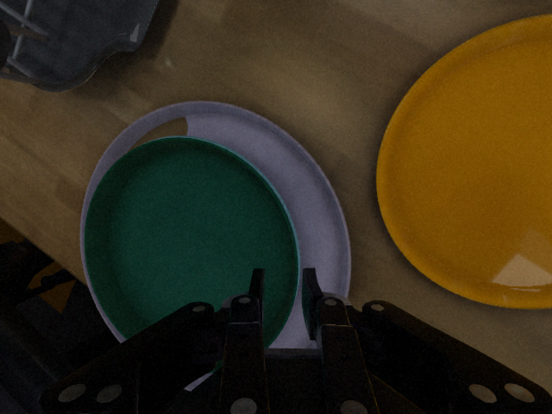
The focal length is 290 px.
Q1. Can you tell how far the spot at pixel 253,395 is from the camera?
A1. 7.0cm

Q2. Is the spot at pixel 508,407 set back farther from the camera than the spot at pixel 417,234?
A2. No

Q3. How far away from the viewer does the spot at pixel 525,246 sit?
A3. 19.0cm

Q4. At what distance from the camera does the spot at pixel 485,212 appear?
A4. 19.3cm

